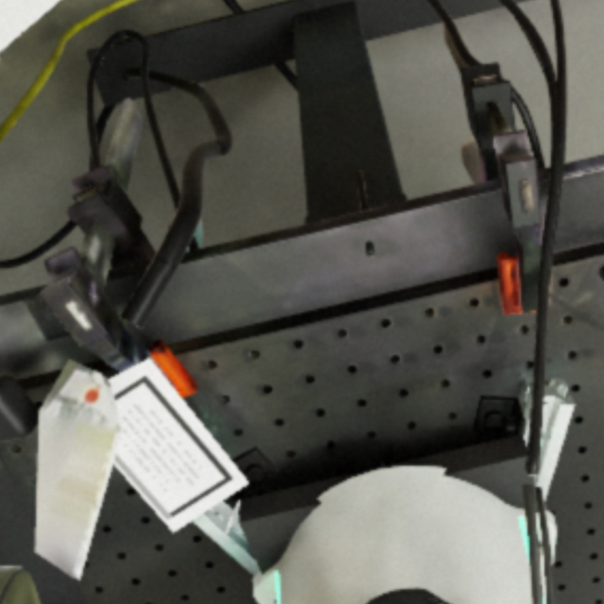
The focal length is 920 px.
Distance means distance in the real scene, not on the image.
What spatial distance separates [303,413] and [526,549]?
0.496ft

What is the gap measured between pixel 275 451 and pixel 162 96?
2.907ft

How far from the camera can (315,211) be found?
72.0 centimetres

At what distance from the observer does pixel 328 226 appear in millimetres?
500

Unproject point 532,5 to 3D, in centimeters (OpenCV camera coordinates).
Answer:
(32.0, -40.7, 127.9)

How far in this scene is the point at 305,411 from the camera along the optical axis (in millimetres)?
545

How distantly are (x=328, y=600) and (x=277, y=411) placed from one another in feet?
0.385

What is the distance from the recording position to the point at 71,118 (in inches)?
53.56

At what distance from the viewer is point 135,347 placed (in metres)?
0.502

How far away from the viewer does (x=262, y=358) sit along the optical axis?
52.5 cm

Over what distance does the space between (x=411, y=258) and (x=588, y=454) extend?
0.180m

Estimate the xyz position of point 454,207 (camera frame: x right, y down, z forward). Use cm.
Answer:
(8.2, -5.0, 49.2)

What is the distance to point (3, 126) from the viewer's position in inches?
33.25

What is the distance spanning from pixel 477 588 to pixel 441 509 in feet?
0.163

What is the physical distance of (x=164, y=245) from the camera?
1.614ft

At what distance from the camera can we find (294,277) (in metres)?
0.514

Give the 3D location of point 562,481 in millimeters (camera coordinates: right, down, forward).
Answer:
(169, 117, 578)

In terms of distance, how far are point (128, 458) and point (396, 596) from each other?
6.39 inches
